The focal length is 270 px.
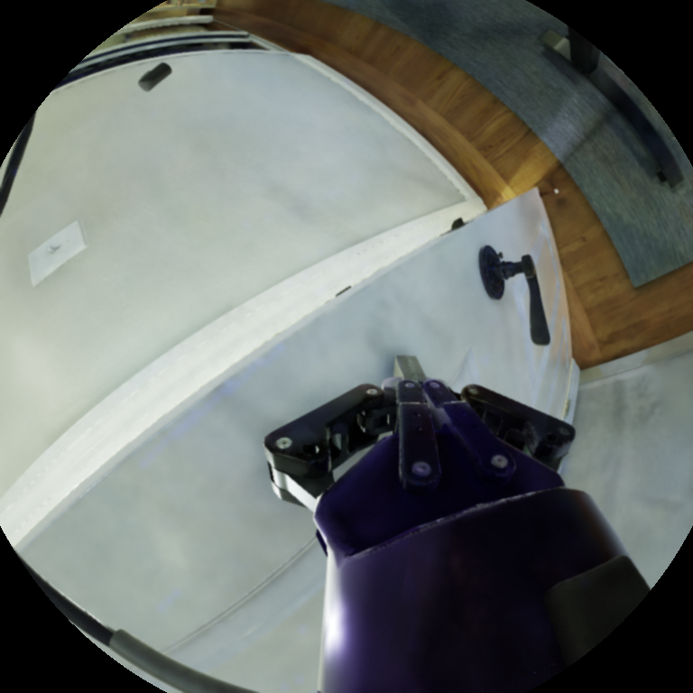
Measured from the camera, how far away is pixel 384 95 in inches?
34.24

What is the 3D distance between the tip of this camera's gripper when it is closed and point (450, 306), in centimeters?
8.4

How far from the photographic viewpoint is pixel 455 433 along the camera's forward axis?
0.285ft

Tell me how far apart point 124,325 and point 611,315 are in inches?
59.85

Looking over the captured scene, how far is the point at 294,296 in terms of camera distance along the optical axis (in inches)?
16.40

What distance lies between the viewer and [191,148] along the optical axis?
1.369 feet

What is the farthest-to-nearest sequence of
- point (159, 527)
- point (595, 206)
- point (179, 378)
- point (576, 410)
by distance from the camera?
point (576, 410) > point (595, 206) > point (179, 378) > point (159, 527)

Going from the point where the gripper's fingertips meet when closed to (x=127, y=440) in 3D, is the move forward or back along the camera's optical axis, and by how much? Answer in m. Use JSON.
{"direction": "forward", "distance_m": 0.084}

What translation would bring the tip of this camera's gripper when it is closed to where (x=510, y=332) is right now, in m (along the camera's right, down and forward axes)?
(0.181, -0.034, 0.143)

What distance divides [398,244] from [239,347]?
0.413 metres

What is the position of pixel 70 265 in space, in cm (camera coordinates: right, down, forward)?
(-45.3, -13.3, 25.9)

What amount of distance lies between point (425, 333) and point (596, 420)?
1.075 metres

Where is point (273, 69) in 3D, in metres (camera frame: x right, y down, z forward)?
(-0.317, -1.211, 0.691)

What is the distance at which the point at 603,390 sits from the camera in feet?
2.486

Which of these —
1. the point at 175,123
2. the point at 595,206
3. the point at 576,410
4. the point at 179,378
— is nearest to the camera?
the point at 179,378

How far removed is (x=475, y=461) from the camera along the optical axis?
0.071m

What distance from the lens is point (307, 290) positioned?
0.431 m

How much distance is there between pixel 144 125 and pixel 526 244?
934 millimetres

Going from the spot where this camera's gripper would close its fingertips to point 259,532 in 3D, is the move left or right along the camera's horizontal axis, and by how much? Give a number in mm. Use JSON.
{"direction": "left", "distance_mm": 81}

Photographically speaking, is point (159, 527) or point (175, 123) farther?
point (175, 123)

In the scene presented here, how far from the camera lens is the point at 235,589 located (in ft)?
0.314

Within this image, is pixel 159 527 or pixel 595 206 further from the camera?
pixel 595 206

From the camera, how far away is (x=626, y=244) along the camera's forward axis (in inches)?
22.13

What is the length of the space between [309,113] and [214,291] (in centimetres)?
73.3

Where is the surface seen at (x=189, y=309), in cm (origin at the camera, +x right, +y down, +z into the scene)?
(-22.9, -5.5, 34.6)

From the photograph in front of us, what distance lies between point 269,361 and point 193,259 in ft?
1.166

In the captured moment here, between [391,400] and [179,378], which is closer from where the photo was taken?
[391,400]
